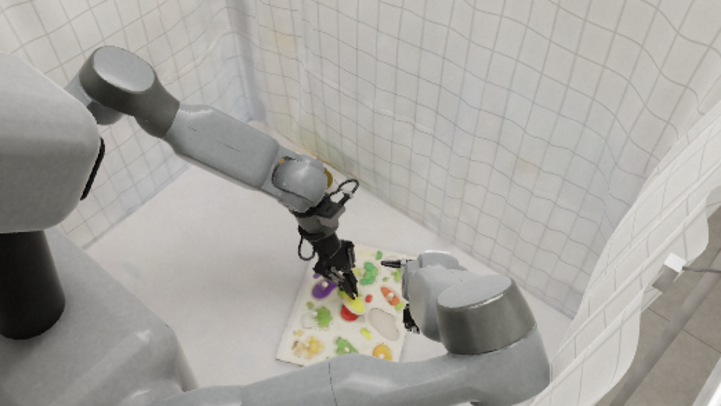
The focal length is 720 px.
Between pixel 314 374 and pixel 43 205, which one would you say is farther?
pixel 314 374

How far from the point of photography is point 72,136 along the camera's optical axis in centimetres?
55.7

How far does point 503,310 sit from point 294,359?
0.809 metres

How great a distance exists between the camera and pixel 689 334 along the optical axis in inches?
88.65

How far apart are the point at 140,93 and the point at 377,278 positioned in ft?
2.092

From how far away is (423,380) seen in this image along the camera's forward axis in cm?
68.1

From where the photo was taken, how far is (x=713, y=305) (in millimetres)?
2312

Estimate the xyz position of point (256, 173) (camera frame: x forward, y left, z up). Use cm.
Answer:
(122.3, 17.6, 5.0)

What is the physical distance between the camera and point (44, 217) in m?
0.574

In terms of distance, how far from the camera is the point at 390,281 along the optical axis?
4.955 ft

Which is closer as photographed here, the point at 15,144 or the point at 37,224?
the point at 15,144

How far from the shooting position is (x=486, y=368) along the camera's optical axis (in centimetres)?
66.8

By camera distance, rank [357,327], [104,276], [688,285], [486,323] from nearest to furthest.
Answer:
1. [486,323]
2. [104,276]
3. [357,327]
4. [688,285]

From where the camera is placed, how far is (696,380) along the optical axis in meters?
2.161

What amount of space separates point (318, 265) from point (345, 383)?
68.2 cm

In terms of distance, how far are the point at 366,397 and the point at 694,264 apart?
80.74 inches

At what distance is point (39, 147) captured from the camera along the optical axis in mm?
532

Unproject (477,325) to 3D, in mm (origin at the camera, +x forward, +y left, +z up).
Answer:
(668, -109, -114)

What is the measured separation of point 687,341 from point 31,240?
6.879ft

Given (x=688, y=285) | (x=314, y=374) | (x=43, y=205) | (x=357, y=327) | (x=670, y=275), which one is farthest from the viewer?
(x=688, y=285)

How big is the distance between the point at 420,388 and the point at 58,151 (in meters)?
0.379

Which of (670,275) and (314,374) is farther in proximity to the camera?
(314,374)

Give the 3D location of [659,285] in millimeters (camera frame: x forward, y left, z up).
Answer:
(436, -182, -50)
